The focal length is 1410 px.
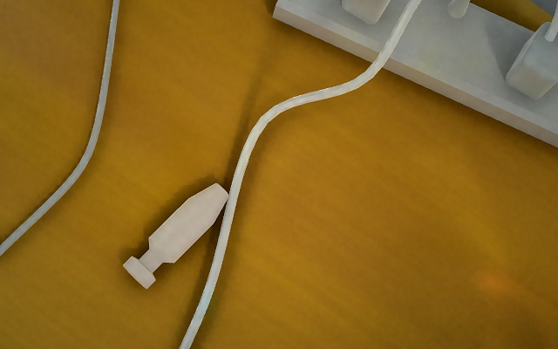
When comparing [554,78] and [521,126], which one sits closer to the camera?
[554,78]

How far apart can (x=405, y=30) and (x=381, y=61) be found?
76 millimetres

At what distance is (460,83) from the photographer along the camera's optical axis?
0.760 meters

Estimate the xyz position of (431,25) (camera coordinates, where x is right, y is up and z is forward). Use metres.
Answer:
(0.082, 0.080, 0.763)

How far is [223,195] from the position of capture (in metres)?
0.751

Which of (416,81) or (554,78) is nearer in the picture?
(554,78)

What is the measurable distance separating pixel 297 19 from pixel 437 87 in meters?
0.085

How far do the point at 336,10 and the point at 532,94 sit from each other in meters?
0.114

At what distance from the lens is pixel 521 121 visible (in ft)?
2.516

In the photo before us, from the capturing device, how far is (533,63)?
28.42 inches

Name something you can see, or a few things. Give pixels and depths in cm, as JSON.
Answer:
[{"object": "white charging cable", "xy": [360, 79], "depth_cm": 69.8}, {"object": "white plug", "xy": [185, 225], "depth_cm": 74.2}]

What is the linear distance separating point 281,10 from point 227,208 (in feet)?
0.365

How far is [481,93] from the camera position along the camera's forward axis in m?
0.760

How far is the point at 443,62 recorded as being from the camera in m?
0.760

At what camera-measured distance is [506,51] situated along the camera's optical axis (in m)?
0.764

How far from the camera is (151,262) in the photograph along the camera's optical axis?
0.740m

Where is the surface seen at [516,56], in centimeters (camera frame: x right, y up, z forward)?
(12.8, 6.4, 76.4)
